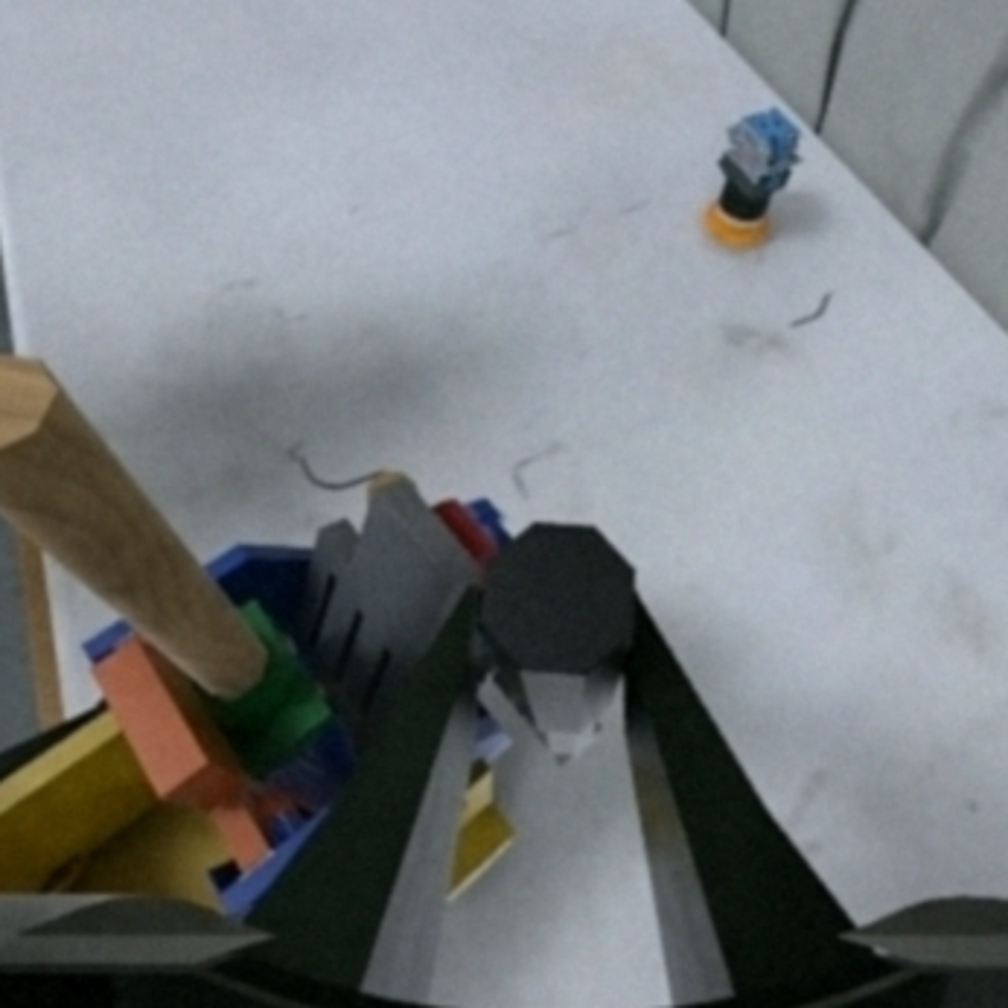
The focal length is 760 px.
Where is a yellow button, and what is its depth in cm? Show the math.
Pixel: (770, 161)
Edges: (716, 236), (781, 111)
Span in pixels = √((781 − 716)² + (236 − 111)²) = 141 px
True span ≈ 8.1 cm
Distance = focal length × true span / span in pixels = 760 × 8.1 / 141 = 43.7 cm
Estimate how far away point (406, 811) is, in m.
0.08
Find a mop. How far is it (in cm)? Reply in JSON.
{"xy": [222, 648], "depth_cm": 12.8}
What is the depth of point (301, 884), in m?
0.08
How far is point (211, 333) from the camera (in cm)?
42.1
